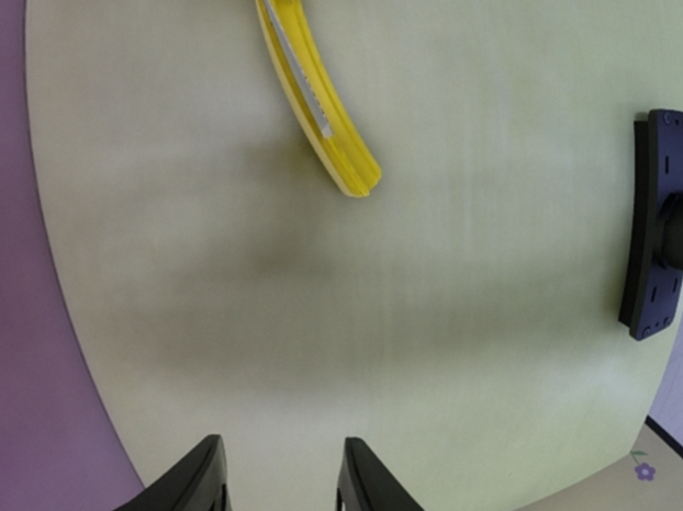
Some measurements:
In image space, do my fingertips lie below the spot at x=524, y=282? yes
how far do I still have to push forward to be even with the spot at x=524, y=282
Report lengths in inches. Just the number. 6.2
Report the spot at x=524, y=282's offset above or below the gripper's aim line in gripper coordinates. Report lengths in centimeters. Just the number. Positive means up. -1.8
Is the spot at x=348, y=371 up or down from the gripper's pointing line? down
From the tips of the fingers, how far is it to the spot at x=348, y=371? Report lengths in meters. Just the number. 0.178
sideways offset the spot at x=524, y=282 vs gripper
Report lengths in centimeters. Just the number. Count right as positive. 16.9
